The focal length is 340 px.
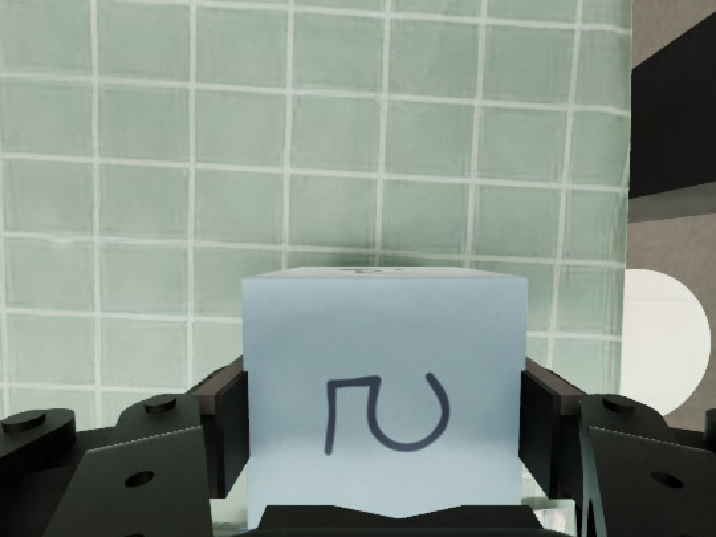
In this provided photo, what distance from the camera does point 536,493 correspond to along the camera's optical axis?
17.3 centimetres

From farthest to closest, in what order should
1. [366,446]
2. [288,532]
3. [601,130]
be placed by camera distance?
[601,130] → [366,446] → [288,532]

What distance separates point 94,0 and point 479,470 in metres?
0.252

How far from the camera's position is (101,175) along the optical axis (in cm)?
17.4

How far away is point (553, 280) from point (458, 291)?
4.61 inches

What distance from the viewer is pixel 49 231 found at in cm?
17.6

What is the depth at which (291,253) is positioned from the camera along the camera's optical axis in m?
0.172

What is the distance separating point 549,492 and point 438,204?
12.9 centimetres

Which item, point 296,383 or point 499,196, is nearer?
point 296,383

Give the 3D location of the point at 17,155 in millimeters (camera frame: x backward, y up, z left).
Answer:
(-175, 55, 165)

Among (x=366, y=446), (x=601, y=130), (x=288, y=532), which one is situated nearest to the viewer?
(x=288, y=532)

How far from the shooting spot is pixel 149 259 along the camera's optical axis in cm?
17.5

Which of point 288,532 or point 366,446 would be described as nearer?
point 288,532

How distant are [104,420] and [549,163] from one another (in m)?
0.264

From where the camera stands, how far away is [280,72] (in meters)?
0.168

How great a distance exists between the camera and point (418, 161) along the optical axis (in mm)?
168

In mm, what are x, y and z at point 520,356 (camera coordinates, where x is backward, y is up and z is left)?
(-79, -22, -40)

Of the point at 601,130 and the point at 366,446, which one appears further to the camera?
the point at 601,130

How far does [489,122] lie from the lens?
166 mm

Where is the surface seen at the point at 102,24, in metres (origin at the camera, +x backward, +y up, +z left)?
(-0.170, 0.116, 0.121)

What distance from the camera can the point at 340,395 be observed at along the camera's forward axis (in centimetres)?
8.2

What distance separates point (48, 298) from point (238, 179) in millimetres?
114
